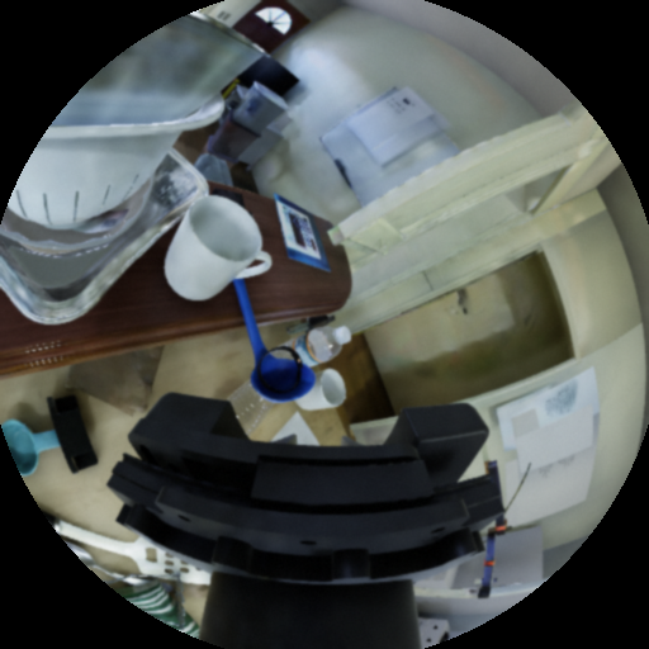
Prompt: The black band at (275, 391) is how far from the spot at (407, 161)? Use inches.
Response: That's roughly 74.3 inches.

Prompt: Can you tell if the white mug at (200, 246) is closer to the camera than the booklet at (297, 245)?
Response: yep

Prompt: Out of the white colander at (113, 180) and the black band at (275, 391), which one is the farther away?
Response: The black band is deeper.

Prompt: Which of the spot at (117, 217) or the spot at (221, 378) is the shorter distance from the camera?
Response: Going with the spot at (117, 217).

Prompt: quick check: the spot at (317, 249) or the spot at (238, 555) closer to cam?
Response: The spot at (238, 555), I think.

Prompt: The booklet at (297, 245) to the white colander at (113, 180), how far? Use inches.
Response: ~14.4 inches

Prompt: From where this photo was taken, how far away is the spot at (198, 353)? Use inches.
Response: Maybe 14.8 inches.

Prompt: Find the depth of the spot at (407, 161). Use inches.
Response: Estimated at 55.6 inches.

